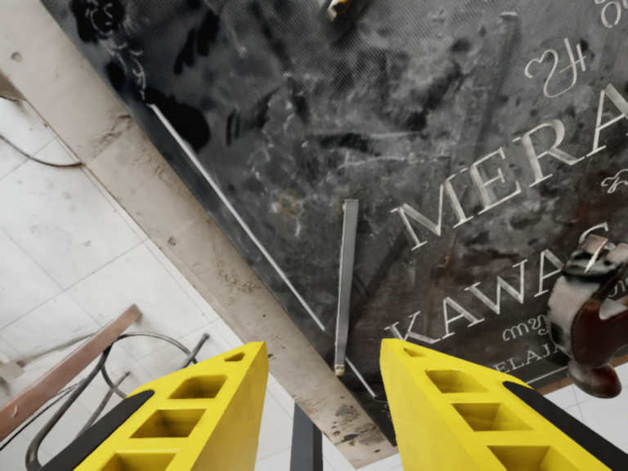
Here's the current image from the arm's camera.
Depth reading at the long chisel at (345, 291)?
A: 0.174 meters
B: 0.439 meters
C: 0.277 meters
Answer:
A
Which is further off, pixel (250, 259) or the metal stool at (33, 460)?
A: the metal stool at (33, 460)
B: pixel (250, 259)
Answer:
A
Say the depth of pixel (462, 126).
A: 0.511 meters
B: 0.270 meters
C: 0.965 meters
D: 0.143 meters
Answer:
D
quick q: pixel (189, 161) under 0.31 meters from the cam?
A: No
B: Yes
Answer:
B
So how far is the metal stool at (33, 460) from pixel (189, 161)?
A: 0.941 meters
B: 2.912 meters
C: 0.535 meters
D: 1.656 meters
Answer:
A
Report the depth value at pixel (366, 97).
A: 0.138 meters
B: 0.209 meters
C: 0.315 meters
Answer:
A
distance from pixel (389, 120) to the long chisel at (345, 291)?
A: 0.200 meters
B: 0.111 meters
Answer:
B
So how far away from us is pixel (389, 120) in this picture?
A: 0.142 meters
B: 0.078 meters
C: 0.043 meters
Answer:
A
